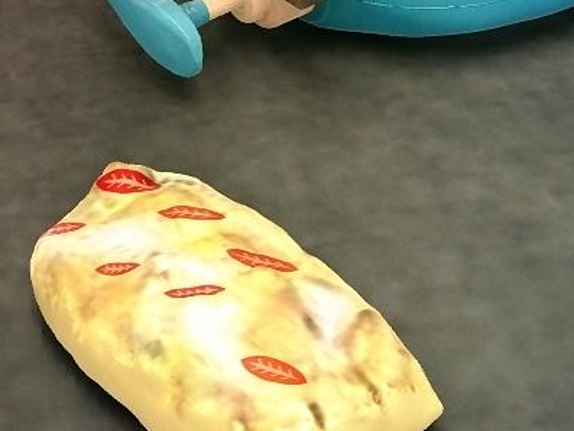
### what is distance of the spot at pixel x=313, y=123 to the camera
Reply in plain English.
The spot at pixel x=313, y=123 appears at a camera distance of 830 mm.

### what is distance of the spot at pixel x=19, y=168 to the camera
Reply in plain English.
The spot at pixel x=19, y=168 appears at a camera distance of 814 mm.

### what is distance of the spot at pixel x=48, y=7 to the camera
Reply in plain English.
The spot at pixel x=48, y=7 appears at a camera distance of 903 mm.

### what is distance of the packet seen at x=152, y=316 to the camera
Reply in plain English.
The packet seen at x=152, y=316 appears at a camera distance of 694 mm.

